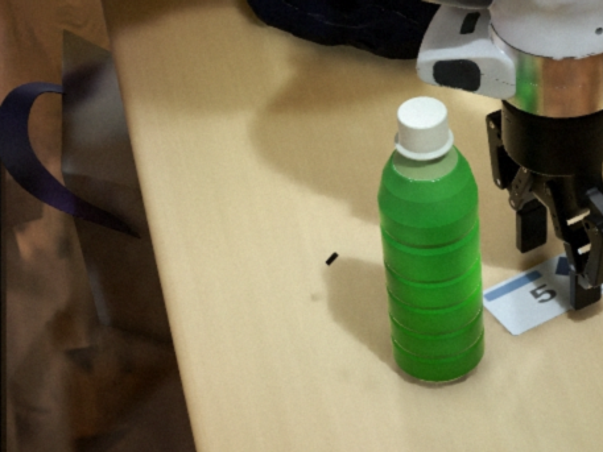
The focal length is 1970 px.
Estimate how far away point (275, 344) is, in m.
1.337
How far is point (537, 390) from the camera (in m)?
1.293
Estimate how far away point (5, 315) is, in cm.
191.9
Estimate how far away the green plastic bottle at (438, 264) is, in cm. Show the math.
Actual size ≈ 6.2 cm
Edges: (384, 268), (481, 261)
Size in pixels = √((481 − 384)² + (268 − 261)²) = 97 px
Distance from the camera = focal length × actual size / size in pixels = 1970 × 6.2 / 97 = 125.9 cm
